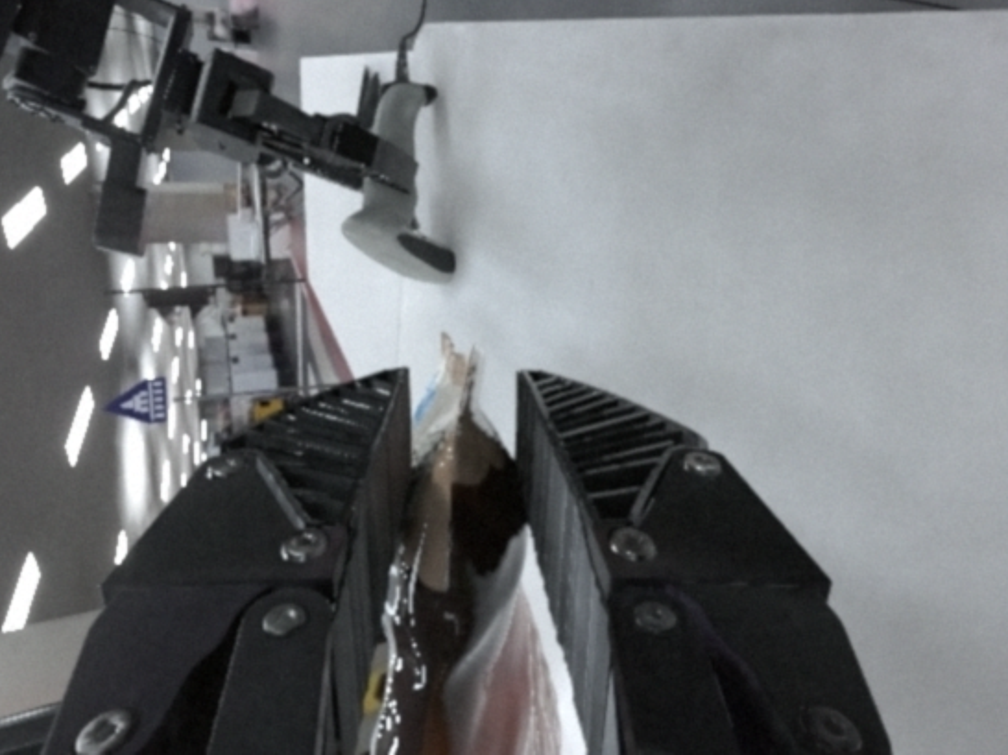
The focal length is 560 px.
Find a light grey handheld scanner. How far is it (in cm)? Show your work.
Location: (390, 235)
Endpoints: (361, 207), (453, 251)
Span in pixels = sqrt((453 - 361)^2 + (251 - 207)^2) = 102 px
Actual span: about 8.4 cm
Distance from the camera = focal length * actual span / span in pixels = 560 * 8.4 / 102 = 46.1 cm
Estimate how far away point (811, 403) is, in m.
0.19
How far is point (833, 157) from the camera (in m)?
0.18
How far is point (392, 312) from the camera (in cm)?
85.1
